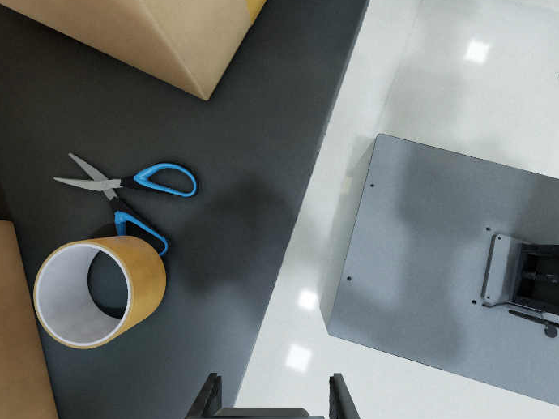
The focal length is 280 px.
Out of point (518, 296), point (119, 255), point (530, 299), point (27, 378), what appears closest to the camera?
point (119, 255)

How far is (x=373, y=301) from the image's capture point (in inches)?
27.81

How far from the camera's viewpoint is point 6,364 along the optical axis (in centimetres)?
25.4

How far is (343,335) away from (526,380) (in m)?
0.440

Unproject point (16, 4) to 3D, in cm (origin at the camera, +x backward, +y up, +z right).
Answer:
(-30.7, 22.0, -28.1)

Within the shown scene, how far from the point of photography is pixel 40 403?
27.0 cm

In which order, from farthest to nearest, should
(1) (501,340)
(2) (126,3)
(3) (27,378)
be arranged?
(1) (501,340) > (3) (27,378) > (2) (126,3)

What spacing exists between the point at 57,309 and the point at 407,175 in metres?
0.739

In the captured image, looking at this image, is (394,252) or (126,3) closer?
(126,3)

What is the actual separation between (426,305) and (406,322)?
66 millimetres

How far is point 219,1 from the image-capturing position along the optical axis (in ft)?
0.794

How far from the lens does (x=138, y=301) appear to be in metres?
0.240

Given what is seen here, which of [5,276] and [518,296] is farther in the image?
[518,296]

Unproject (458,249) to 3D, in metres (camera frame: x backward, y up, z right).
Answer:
(-0.707, -0.100, 0.454)

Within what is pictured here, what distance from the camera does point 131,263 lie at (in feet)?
0.788

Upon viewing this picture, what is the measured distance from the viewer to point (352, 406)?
0.120m

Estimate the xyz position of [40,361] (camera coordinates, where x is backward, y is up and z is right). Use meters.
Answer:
(-0.283, -0.145, -0.228)

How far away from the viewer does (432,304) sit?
697mm

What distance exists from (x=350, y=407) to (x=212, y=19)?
11.53 inches

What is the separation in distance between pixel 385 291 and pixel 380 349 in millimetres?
139

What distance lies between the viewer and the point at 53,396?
0.282m

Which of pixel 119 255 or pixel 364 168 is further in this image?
pixel 364 168

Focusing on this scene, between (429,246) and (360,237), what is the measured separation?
6.97 inches
